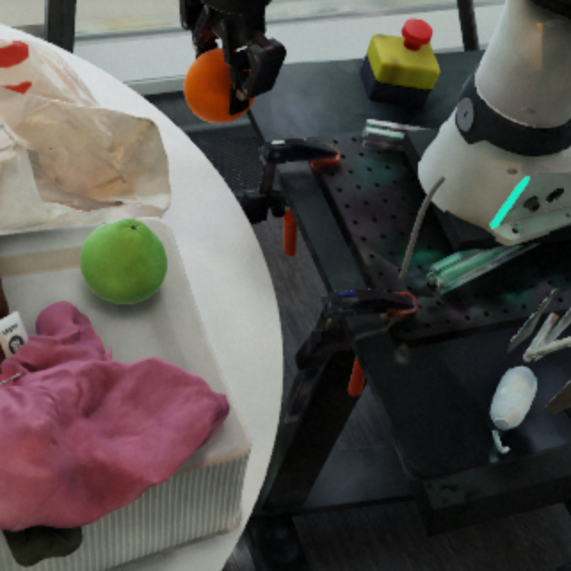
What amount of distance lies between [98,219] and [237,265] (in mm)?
236

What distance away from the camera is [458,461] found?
37.91 inches

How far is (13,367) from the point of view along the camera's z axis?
30.52 inches

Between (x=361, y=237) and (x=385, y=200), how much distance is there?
0.235ft

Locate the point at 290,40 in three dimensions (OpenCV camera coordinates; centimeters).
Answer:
(1.3, -65.3, 261.2)

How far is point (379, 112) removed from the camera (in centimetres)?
126.2

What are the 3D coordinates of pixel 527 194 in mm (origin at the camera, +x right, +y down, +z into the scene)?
(265, -98, 1072)

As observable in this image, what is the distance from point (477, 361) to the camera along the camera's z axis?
104.6 cm

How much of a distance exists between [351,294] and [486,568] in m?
1.038

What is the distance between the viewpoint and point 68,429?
72.5 centimetres

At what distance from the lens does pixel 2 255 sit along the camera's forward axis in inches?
34.27

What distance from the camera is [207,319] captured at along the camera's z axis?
1077mm

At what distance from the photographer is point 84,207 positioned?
1.107 m
